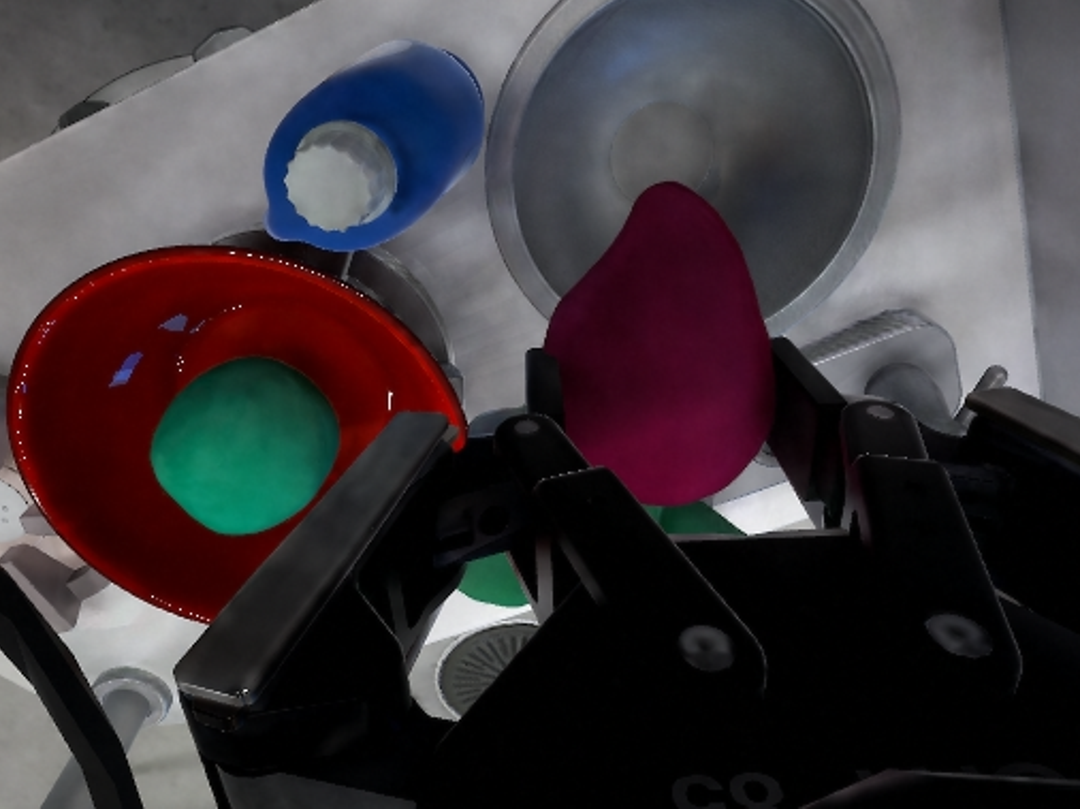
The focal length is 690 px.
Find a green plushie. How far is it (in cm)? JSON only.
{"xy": [267, 451], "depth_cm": 23.9}
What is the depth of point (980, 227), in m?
0.291
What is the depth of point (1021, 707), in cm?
7.0
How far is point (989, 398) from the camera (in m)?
0.116
